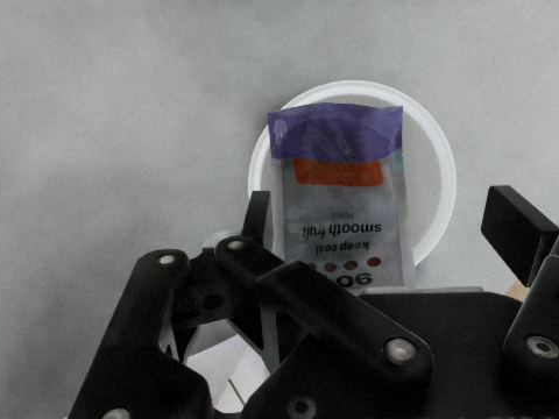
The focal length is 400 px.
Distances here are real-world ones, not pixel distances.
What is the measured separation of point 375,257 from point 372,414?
0.150m

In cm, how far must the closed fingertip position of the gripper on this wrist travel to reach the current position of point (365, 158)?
4.1

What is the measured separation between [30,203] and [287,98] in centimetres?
17.2

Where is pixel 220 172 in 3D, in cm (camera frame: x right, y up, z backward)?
(-3.5, 2.2, -23.9)

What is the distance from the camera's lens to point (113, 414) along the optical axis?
0.223 ft

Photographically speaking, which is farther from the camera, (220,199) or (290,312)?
(220,199)

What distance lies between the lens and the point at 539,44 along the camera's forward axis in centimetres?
21.2

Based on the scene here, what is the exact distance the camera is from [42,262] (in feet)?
0.840

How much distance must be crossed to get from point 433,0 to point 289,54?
3.40 inches

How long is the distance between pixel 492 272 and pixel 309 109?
139mm

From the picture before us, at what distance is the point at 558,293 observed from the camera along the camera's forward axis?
0.082 m

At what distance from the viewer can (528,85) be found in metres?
0.214

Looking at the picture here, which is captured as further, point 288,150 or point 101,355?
point 288,150

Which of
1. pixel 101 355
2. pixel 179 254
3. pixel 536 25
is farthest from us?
pixel 536 25

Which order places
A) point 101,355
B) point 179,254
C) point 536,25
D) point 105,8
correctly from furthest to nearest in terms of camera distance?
point 105,8 → point 536,25 → point 179,254 → point 101,355

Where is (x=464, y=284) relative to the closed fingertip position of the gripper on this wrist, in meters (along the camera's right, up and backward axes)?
(0.066, -0.049, -0.056)

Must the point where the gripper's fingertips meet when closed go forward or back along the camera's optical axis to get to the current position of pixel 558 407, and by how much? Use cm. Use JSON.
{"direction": "back", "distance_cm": 10.1}

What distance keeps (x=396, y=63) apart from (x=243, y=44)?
8.9 centimetres

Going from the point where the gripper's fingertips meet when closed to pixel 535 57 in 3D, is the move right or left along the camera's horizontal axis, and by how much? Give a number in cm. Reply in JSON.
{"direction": "right", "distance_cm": 10.2}

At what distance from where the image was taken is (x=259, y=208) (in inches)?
5.46

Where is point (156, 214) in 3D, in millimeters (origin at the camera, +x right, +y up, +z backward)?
(-74, -3, -245)

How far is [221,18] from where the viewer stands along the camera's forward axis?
0.771ft

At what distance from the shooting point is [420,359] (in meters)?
0.069

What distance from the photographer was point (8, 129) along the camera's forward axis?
0.838 ft

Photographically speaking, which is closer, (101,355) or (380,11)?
(101,355)

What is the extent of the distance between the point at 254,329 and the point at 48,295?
0.199 metres

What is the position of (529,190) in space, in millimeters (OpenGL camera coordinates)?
(141, 11, -216)
